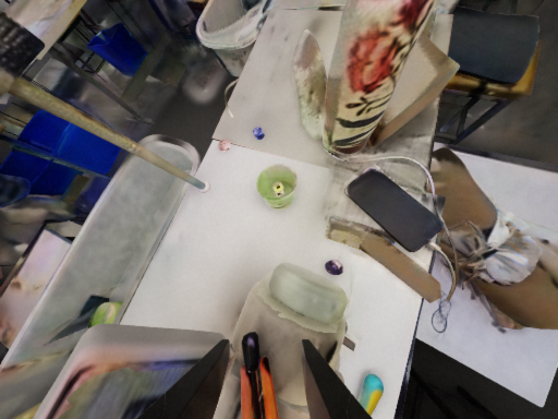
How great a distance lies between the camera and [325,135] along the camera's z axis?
343mm

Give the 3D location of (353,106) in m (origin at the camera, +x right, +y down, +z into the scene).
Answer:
(0.107, -0.147, 0.237)

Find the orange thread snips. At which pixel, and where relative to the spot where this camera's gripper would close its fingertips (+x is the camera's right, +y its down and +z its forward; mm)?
[252,393], offset (-11, 46, 20)

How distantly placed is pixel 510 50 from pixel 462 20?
9.42 inches

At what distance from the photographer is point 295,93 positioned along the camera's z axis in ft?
1.44

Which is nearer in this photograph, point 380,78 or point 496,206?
point 380,78

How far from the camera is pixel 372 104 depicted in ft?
0.75

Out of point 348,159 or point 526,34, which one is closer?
point 348,159

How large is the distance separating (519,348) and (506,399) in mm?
628

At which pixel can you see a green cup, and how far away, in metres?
(287, 179), 0.356 metres

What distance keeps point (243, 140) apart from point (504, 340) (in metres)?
0.90

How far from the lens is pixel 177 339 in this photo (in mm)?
100

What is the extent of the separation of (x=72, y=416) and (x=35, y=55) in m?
0.27

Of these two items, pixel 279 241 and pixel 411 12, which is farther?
pixel 279 241

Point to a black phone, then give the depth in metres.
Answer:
(411, 223), 0.305 metres

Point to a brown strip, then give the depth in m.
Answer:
[388,254], 0.304 m

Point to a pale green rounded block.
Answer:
[302, 286]

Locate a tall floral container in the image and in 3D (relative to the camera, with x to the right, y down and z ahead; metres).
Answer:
[354, 73], at (0.092, -0.164, 0.200)

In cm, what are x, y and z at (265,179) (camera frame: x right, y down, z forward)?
(-2.9, -6.4, 35.3)

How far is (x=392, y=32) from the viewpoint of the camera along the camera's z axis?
155 mm

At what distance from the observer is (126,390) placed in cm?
7.6

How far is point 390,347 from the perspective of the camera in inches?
10.84

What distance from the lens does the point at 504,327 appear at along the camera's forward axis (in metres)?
0.46
